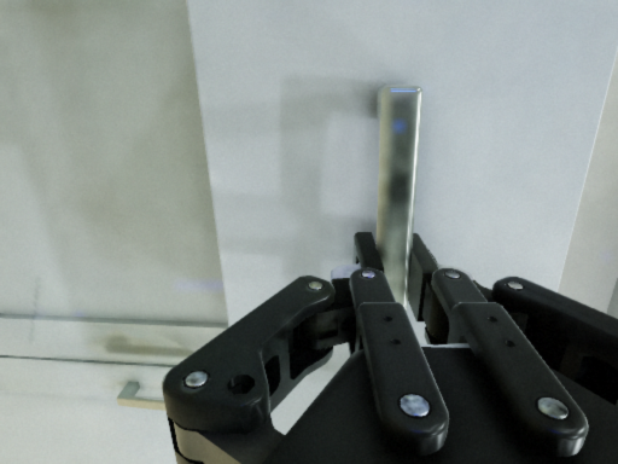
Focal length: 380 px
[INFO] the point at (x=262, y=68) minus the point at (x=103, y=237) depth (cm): -26
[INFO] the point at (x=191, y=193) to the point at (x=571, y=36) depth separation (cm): 25
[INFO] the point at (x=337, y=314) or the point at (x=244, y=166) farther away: point at (x=244, y=166)
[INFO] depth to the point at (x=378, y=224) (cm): 14
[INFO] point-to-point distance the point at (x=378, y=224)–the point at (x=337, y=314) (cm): 4
